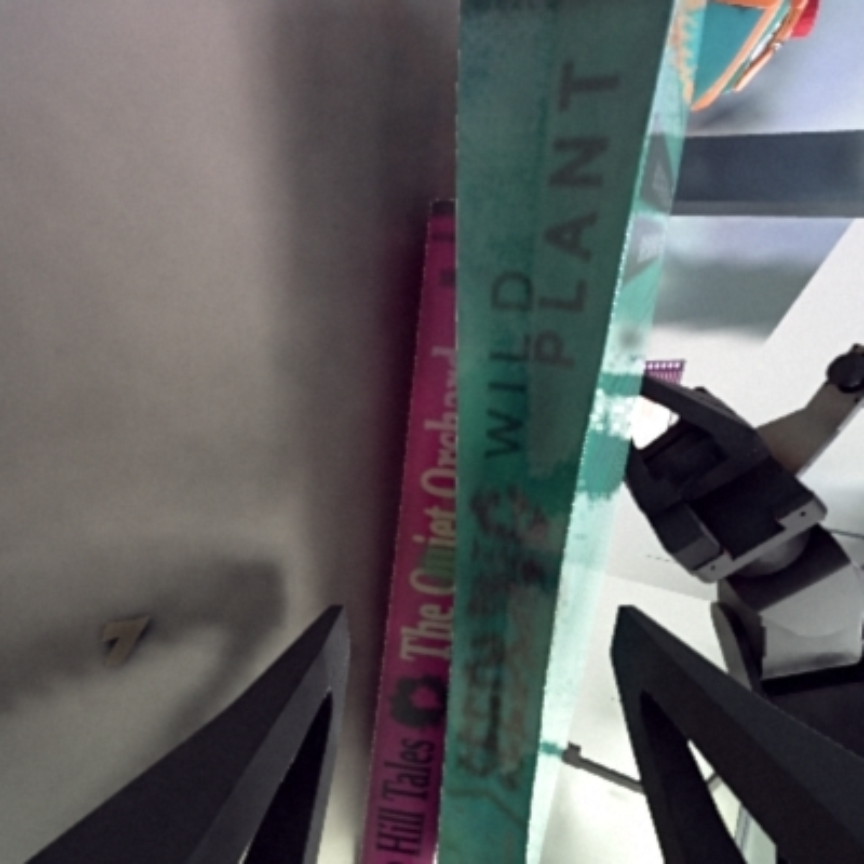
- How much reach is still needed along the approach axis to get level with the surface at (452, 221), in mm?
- Approximately 61 millimeters.
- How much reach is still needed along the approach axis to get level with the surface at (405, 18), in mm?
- Approximately 60 millimeters.
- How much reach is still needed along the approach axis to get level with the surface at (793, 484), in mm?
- Approximately 125 millimeters.
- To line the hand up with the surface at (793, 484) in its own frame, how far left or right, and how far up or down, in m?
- Move 0.159 meters right and 0.039 meters down.
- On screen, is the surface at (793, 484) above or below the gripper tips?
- In the image, the surface at (793, 484) is above the gripper tips.
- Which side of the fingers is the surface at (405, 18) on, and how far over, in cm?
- Best guess: 1.6 centimeters left.
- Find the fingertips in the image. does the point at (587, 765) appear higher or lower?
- The point at (587, 765) is lower in the image.
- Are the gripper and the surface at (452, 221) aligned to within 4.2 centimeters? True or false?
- False
